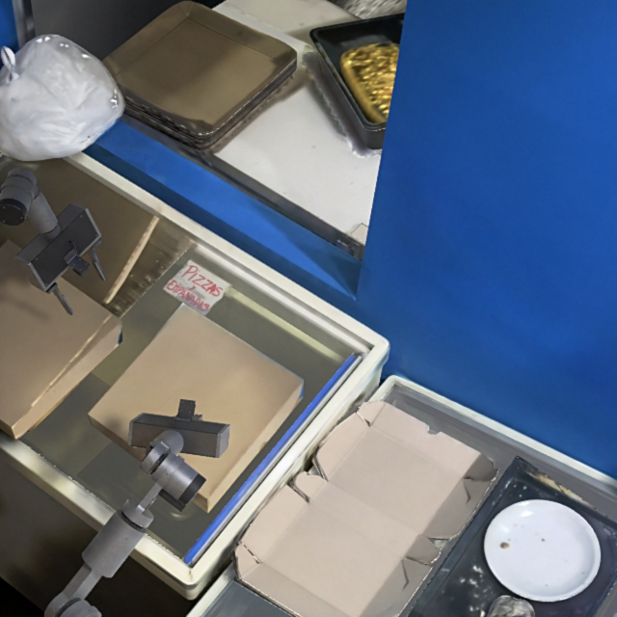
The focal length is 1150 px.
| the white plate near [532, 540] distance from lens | 2.18m |
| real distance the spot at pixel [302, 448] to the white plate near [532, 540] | 0.48m |
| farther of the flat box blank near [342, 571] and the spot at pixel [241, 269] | the spot at pixel [241, 269] |
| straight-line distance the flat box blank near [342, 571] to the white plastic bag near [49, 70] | 1.30m |
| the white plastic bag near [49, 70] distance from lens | 2.61m |
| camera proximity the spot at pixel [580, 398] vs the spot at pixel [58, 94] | the spot at pixel [580, 398] |
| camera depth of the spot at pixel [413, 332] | 2.38m |
